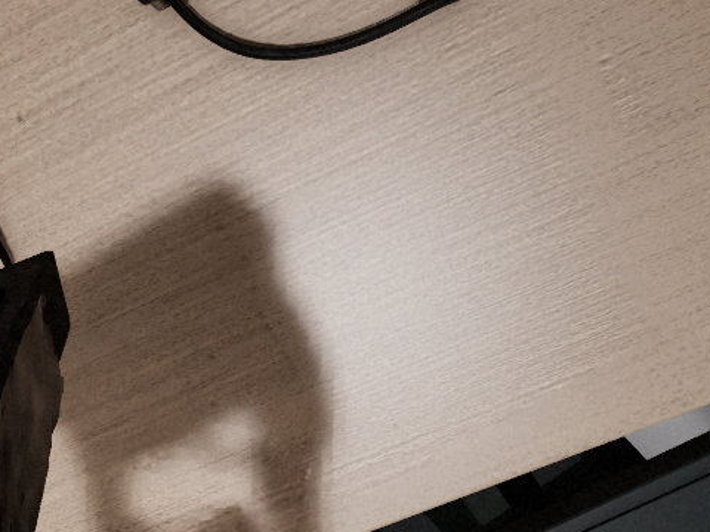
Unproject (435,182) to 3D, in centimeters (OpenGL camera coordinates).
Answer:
(2.9, 3.0, -37.9)

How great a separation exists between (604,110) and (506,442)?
5.19 inches

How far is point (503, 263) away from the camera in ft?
1.26

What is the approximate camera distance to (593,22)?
1.166ft

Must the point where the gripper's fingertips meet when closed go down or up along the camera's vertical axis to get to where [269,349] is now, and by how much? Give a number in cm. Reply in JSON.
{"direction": "down", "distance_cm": 3.1}

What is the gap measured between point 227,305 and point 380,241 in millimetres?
65

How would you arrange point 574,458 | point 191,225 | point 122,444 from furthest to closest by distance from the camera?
point 574,458
point 122,444
point 191,225

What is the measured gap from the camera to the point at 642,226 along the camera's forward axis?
37.4 centimetres

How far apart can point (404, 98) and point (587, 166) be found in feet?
0.23

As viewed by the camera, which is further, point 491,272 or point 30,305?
point 491,272

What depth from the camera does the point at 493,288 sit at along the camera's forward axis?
389 mm

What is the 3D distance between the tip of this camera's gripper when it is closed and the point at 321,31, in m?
0.26

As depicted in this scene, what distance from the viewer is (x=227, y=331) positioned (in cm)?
40.8

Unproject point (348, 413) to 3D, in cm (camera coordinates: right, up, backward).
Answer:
(-0.3, -5.7, -41.2)

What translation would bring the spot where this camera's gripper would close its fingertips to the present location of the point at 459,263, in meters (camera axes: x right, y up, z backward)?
(0.031, 0.002, -0.264)

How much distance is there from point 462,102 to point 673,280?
9.9 cm

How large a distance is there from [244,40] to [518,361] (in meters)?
0.15

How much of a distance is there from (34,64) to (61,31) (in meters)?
0.02

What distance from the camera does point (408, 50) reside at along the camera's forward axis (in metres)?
0.37

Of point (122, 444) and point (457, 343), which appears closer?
point (457, 343)

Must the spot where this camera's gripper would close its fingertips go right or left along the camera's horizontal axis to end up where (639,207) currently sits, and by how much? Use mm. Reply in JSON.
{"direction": "right", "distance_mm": 93}

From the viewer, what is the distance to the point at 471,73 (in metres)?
0.37

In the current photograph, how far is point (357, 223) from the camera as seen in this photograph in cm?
38.8

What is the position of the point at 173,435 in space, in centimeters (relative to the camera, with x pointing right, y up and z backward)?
(-7.3, -6.8, -42.5)

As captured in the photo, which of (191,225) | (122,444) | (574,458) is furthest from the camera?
(574,458)

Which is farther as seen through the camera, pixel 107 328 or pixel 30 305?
pixel 107 328

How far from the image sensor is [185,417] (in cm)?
42.2
